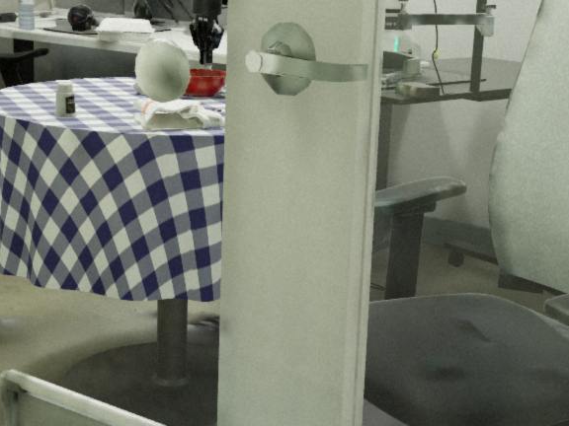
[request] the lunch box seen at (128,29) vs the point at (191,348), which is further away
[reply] The lunch box seen at (128,29).
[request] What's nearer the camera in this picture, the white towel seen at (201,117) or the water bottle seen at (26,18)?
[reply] The white towel.
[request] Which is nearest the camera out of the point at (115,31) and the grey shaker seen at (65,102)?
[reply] The grey shaker seen at (65,102).
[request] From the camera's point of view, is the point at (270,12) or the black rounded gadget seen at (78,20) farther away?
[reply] The black rounded gadget seen at (78,20).
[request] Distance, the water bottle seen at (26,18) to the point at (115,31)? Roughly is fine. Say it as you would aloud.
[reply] Forty-nine centimetres.
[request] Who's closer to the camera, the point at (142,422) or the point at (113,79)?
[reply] The point at (142,422).
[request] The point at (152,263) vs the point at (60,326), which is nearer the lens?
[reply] The point at (152,263).
